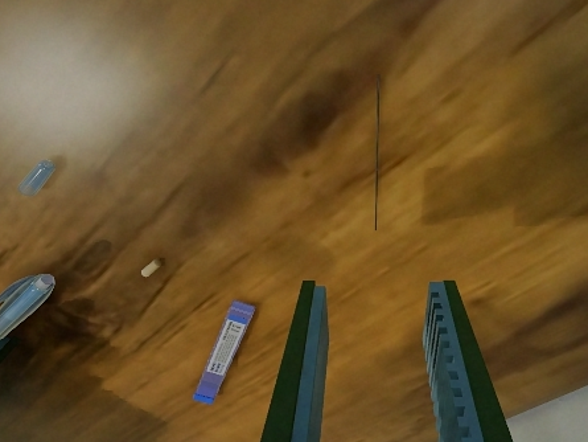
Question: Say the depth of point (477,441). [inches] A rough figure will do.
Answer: Roughly 3 in

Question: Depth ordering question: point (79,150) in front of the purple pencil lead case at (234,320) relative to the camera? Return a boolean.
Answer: True

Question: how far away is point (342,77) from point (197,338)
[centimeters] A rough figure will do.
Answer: Roughly 15 cm

